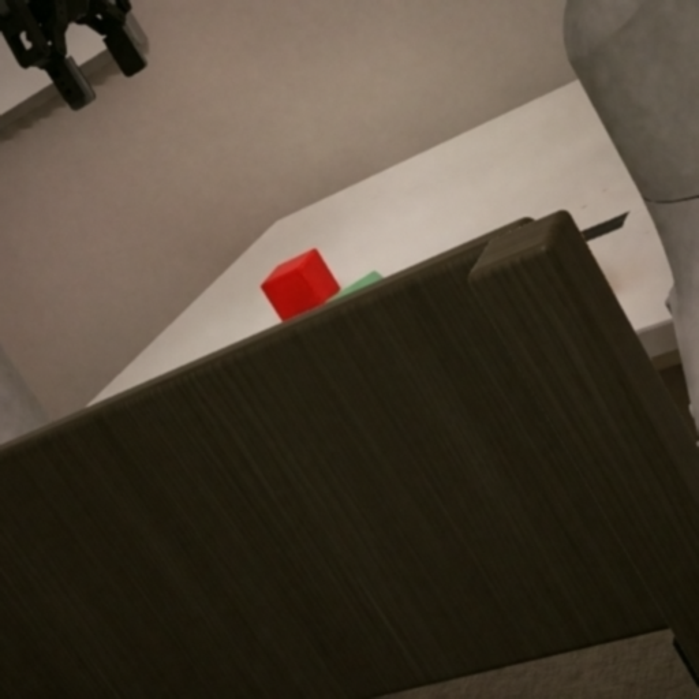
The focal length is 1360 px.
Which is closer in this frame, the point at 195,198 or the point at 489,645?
the point at 489,645

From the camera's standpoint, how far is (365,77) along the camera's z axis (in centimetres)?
164.0

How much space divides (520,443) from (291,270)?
77.6 cm

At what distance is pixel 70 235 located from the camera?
76.81 inches

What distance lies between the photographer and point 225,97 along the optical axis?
1732mm

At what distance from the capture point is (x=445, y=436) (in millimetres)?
479

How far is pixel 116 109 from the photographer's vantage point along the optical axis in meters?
1.808

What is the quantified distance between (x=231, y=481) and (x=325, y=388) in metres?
0.064

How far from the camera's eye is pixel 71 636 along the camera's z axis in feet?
1.973

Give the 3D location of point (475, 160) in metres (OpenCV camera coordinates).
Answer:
(0.135, -0.202, 1.452)

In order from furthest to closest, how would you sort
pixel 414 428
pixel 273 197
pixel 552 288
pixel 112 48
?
pixel 273 197 > pixel 112 48 > pixel 414 428 > pixel 552 288

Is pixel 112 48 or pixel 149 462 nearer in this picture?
pixel 149 462

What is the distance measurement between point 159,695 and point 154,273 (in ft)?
4.473

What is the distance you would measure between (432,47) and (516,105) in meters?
0.120

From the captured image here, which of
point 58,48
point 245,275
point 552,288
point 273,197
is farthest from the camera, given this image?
point 273,197

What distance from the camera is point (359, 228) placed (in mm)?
1469

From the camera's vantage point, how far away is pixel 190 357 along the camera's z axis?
1372 millimetres

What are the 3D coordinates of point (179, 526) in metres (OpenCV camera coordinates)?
(-0.068, 0.071, 0.546)

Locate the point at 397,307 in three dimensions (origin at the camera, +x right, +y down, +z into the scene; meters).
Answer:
(0.016, -0.014, 0.460)

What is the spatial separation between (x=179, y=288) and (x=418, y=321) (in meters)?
1.486

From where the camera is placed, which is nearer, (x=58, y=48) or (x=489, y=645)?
(x=489, y=645)

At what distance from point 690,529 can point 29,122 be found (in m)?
1.589

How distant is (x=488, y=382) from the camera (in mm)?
462
